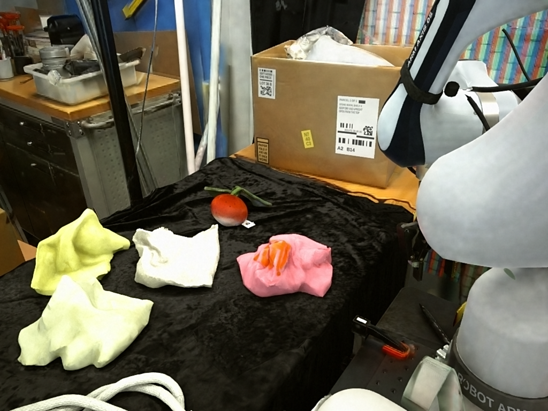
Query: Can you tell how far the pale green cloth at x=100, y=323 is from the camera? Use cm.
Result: 66.4
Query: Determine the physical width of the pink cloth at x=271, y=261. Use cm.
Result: 17.6
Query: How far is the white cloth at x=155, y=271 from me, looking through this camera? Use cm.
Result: 78.7
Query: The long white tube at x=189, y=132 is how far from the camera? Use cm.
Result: 179.8
